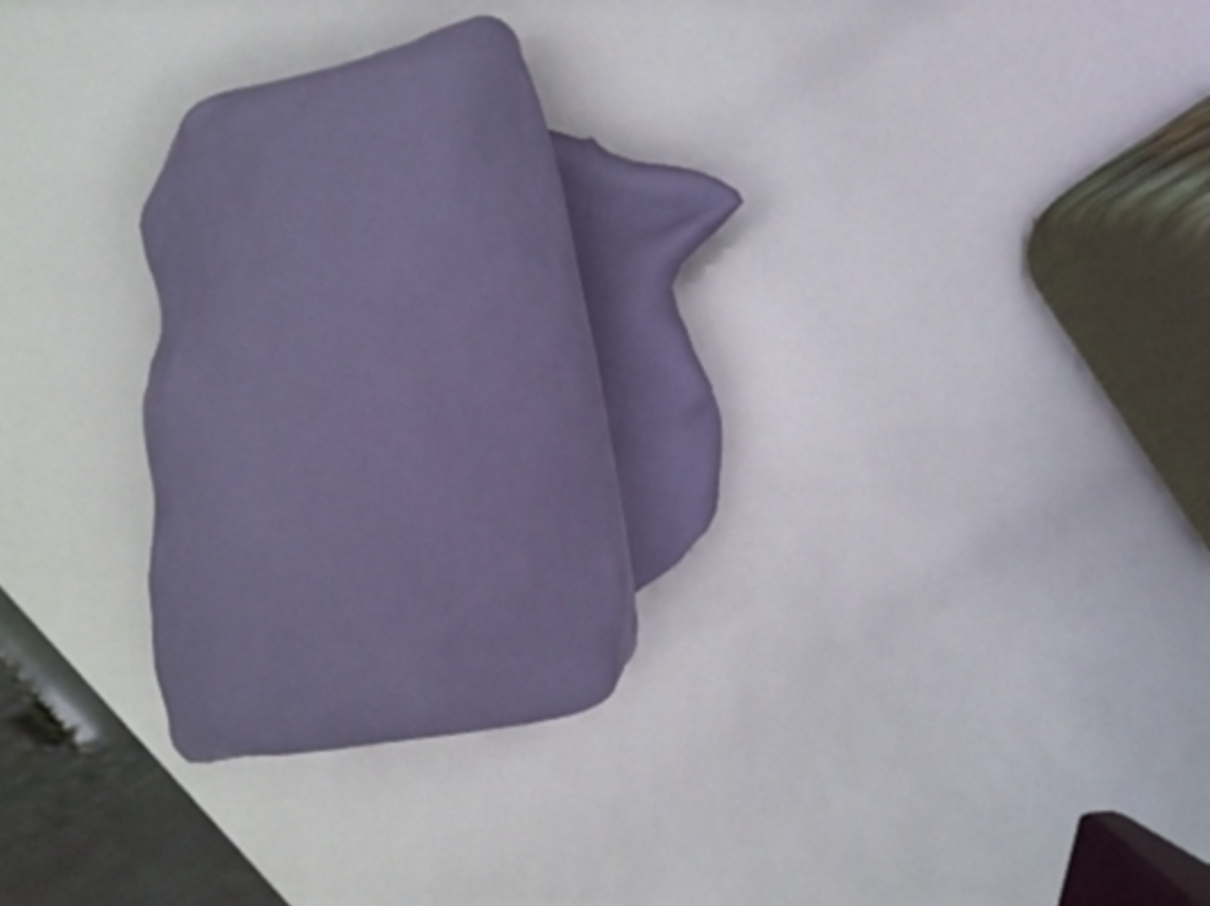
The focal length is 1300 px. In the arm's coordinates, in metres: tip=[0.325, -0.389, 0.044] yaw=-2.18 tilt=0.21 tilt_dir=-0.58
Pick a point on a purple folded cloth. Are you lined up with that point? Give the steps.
Purple folded cloth: pixel (364, 232)
Going straight down, the gripper lands at: (510, 544)
Error right in the image ≈ -0.019 m
Error up in the image ≈ 0.045 m
Image right, in the arm's axes = (cos(yaw), sin(yaw)) = (cos(-2.18), sin(-2.18)) = (-0.572, -0.820)
Image up, in the arm's axes = (-sin(yaw), cos(yaw)) = (0.820, -0.572)
Move = error right × image right + error up × image up = -0.019 × (-0.572, -0.820) + 0.045 × (0.820, -0.572) = (0.048, -0.010) m
New position = tip + move = (0.325, -0.389) + (0.048, -0.010) = (0.373, -0.399) m
Distance to move = √(0.048² + (-0.010)²) = 0.049 m
Lined up (within 0.02 m)? 0.049 ≥ 0.02, so no
